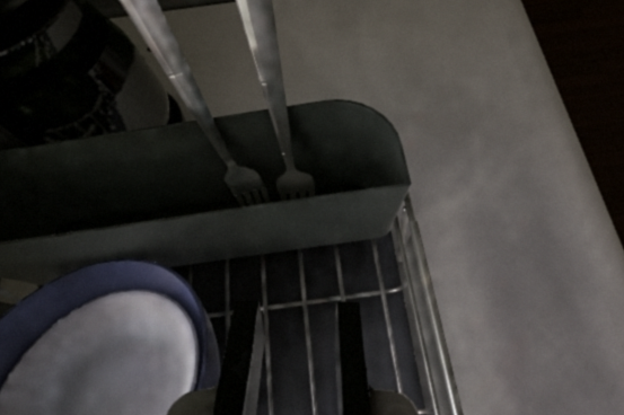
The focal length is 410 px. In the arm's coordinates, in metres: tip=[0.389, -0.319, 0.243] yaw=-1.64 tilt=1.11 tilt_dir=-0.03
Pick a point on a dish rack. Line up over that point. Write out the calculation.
Dish rack: pixel (415, 264)
Spot straight below the gripper: (335, 364)
Gap right in the picture: about 0.060 m
Gap up in the picture: about 0.058 m
Picture right, in the arm's axes = (cos(yaw), sin(yaw)) = (cos(-1.64), sin(-1.64)) = (-0.069, -0.998)
Picture up, in the arm's axes = (-sin(yaw), cos(yaw)) = (0.998, -0.069)
Move = gap right * picture right + gap up * picture up = 0.060 * (-0.069, -0.998) + 0.058 * (0.998, -0.069) = (0.054, -0.064) m
Goal = tip + move = (0.389, -0.319) + (0.054, -0.064) = (0.443, -0.383) m
Length of the move = sqrt(0.054^2 + (-0.064)^2) = 0.084 m
Lined up before the move (within 0.02 m)? 0.084 >= 0.02, so no
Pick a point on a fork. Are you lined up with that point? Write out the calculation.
Fork: pixel (149, 9)
Spot straight below the gripper: (335, 364)
Gap right in the picture: about -0.085 m
Gap up in the picture: about 0.165 m
Picture right, in the arm's axes = (cos(yaw), sin(yaw)) = (cos(-1.64), sin(-1.64)) = (-0.069, -0.998)
Picture up, in the arm's axes = (-sin(yaw), cos(yaw)) = (0.998, -0.069)
Move = gap right * picture right + gap up * picture up = -0.085 * (-0.069, -0.998) + 0.165 * (0.998, -0.069) = (0.171, 0.073) m
Goal = tip + move = (0.389, -0.319) + (0.171, 0.073) = (0.560, -0.246) m
Length of the move = sqrt(0.171^2 + 0.073^2) = 0.186 m
Lined up (within 0.02 m)? 0.186 >= 0.02, so no
